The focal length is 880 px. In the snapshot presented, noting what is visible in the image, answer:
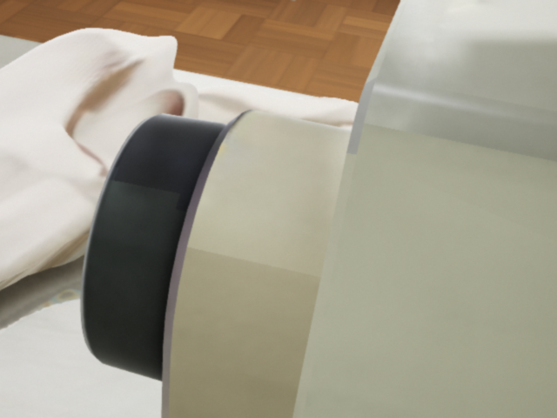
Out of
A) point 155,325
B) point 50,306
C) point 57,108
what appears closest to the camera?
point 155,325

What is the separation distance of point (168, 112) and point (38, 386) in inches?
4.15

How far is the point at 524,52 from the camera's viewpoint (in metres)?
0.143

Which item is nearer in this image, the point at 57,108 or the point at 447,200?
the point at 447,200

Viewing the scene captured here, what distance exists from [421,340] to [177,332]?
6.5 centimetres

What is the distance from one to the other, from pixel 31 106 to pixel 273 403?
0.179m

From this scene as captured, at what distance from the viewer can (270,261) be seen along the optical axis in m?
0.168

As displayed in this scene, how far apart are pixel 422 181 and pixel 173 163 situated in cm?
7.4

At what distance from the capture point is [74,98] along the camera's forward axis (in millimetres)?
314

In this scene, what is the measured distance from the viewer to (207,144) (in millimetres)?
187

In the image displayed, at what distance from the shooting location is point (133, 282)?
177mm

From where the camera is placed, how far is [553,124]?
122 millimetres

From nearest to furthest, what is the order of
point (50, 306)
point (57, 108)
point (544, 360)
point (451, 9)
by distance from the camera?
point (544, 360) < point (451, 9) < point (50, 306) < point (57, 108)

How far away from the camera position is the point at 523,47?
0.477 ft

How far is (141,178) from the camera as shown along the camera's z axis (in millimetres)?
181

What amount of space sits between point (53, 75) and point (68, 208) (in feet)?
0.215

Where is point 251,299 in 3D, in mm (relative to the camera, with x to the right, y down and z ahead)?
(-5, 17, 169)

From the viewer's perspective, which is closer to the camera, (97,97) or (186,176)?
(186,176)

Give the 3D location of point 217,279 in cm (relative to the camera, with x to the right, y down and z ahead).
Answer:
(-1.2, 1.4, 17.0)

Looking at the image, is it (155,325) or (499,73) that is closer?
(499,73)

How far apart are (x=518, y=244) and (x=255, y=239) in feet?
0.204

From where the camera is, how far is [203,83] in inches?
16.78

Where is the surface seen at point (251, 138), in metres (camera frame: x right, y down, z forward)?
(-0.006, -0.015, 0.183)
